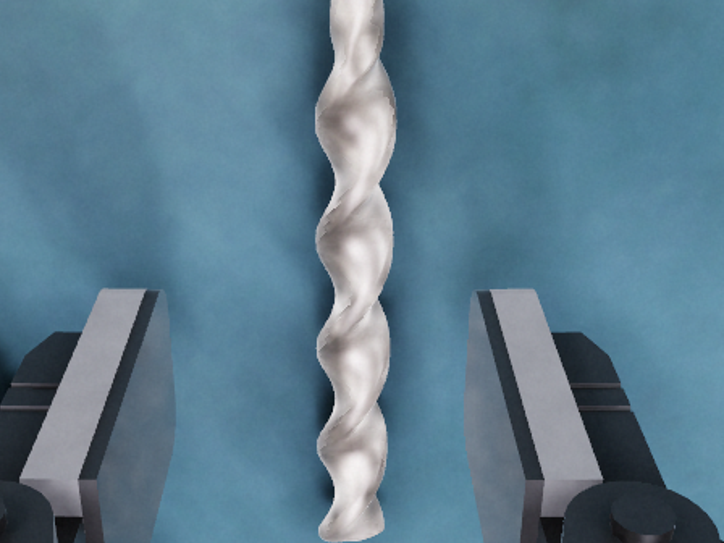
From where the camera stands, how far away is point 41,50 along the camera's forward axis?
0.426ft

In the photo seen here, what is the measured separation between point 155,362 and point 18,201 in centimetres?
3.2

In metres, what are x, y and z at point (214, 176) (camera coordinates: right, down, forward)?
(-0.018, -0.012, 0.138)

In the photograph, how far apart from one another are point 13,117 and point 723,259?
0.090m

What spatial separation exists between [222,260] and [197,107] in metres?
0.021

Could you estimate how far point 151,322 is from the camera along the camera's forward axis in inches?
4.72

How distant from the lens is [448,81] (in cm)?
13.2

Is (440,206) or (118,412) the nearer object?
(118,412)

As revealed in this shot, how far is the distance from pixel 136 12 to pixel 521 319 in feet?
0.183

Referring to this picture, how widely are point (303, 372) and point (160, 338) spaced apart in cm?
3.0

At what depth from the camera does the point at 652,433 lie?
0.156m

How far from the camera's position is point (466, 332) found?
5.84 inches

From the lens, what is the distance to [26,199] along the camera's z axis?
13.9 cm

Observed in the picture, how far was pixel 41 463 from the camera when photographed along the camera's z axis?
9.7 centimetres

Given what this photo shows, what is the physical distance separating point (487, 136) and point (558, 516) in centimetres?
5.3

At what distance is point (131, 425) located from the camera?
0.361ft

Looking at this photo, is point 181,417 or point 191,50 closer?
point 191,50

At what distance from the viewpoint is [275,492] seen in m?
0.161

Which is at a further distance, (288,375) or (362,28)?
(288,375)

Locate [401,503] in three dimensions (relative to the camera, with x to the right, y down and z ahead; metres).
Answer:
(0.006, 0.033, 0.162)

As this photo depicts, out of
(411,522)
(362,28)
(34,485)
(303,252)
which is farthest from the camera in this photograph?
(411,522)

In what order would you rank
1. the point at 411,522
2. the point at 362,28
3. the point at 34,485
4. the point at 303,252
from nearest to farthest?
the point at 34,485 → the point at 362,28 → the point at 303,252 → the point at 411,522

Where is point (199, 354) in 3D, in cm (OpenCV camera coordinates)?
(-2.2, 1.1, 15.0)
